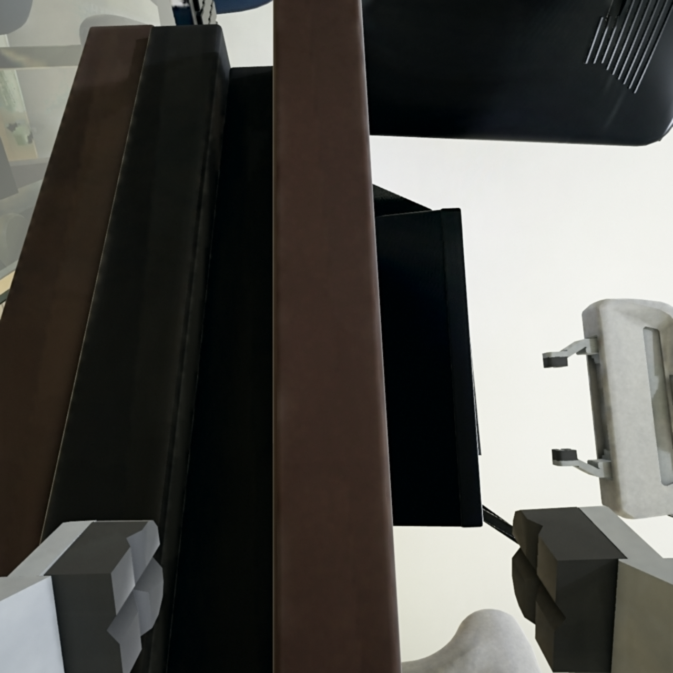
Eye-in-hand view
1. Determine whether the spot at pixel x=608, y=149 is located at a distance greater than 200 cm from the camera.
no
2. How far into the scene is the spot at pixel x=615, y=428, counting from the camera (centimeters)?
approximately 45 cm
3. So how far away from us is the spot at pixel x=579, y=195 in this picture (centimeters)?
approximately 147 cm
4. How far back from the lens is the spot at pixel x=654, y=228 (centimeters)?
approximately 152 cm
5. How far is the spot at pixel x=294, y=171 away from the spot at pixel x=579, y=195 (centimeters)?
approximately 156 cm
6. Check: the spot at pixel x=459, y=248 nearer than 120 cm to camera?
yes
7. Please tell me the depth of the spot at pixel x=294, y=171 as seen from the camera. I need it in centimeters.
approximately 14 cm
